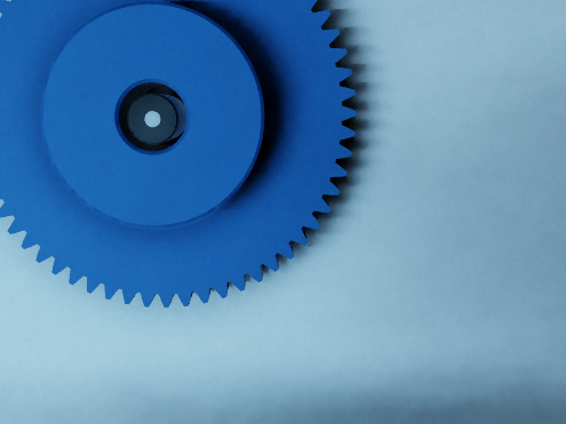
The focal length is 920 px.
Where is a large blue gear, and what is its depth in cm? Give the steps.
Location: (124, 229)
Opposite edges: (0, 17), (330, 211)
Span in the image = √((330 - 0)² + (211 - 17)²) = 383 px
Physical span ≈ 6.0 cm
Depth = focal length × physical span / span in the image = 920 × 6.0 / 383 = 14.4 cm
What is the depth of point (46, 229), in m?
0.150
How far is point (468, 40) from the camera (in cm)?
15.5
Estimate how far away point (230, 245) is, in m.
0.151
